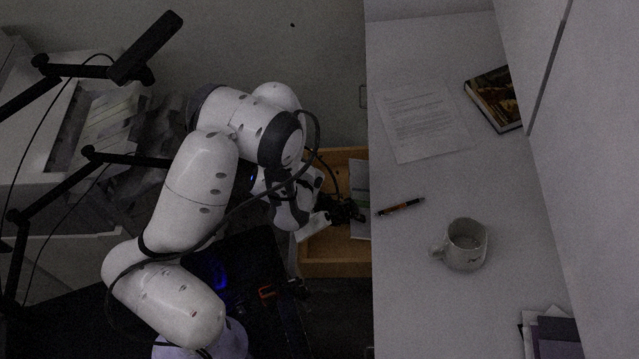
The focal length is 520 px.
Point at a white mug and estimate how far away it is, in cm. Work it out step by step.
Location: (456, 242)
Edge pixels: (450, 266), (473, 217)
Size in the image = sqrt((473 - 450)**2 + (266 - 217)**2) = 54 px
Real size ~ 13.2 cm
Depth = focal length * real size / size in the image = 520 * 13.2 / 54 = 127.1 cm
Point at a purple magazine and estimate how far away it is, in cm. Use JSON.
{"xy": [536, 328], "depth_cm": 110.8}
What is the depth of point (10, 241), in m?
1.684
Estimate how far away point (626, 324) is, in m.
0.534
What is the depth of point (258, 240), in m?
1.371
